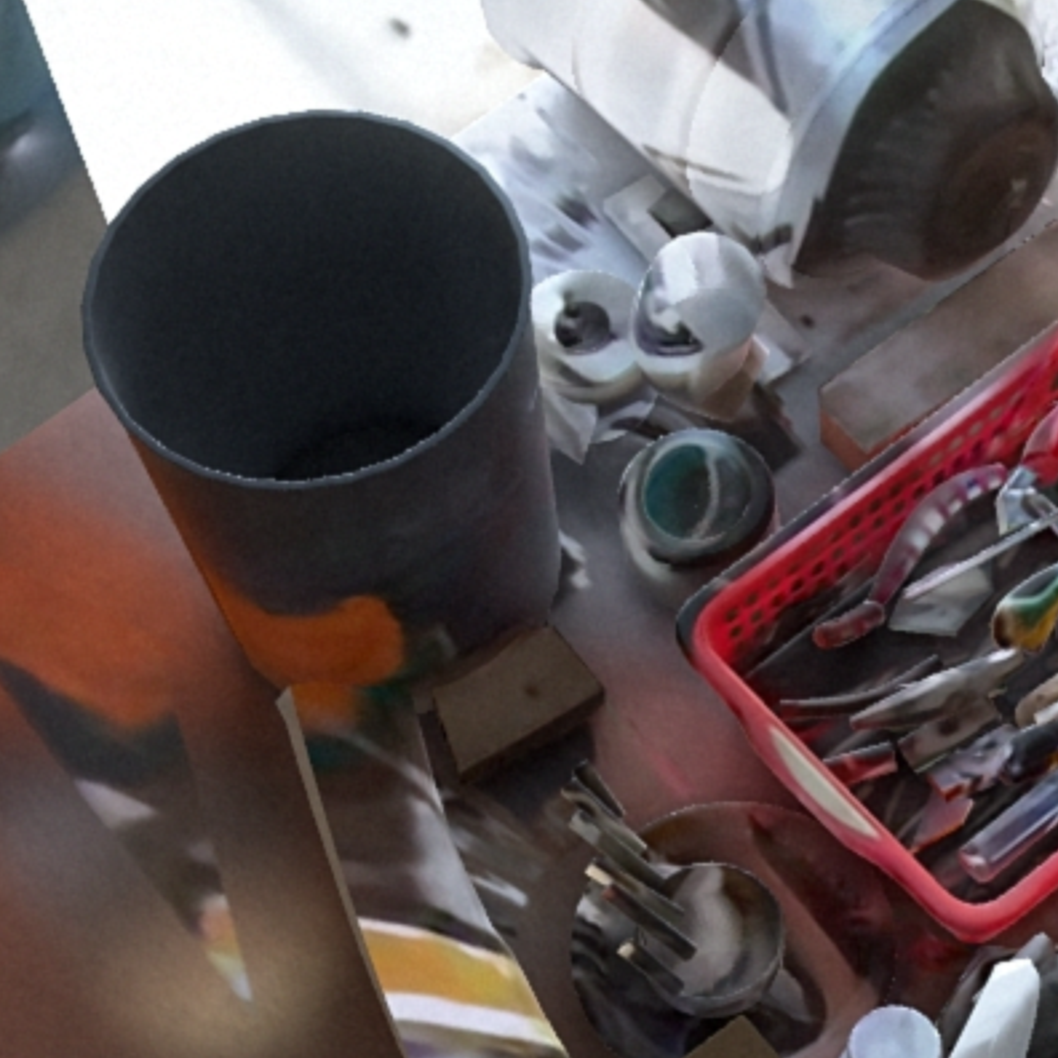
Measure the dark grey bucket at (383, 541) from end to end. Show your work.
Actual span ~ 27.0 cm
Edge pixels: (216, 133), (499, 651)
Apparent span = sqrt((499 - 216)**2 + (651 - 133)**2) = 590 px
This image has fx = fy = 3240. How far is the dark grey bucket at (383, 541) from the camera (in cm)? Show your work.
Distance = focal length * actual span / apparent span = 3240 * 27.0 / 590 = 148.3 cm
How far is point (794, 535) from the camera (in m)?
1.499
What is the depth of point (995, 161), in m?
1.519
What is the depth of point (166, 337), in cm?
146.8
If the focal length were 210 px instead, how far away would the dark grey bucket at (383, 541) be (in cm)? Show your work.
Distance = focal length * actual span / apparent span = 210 * 27.0 / 590 = 9.6 cm
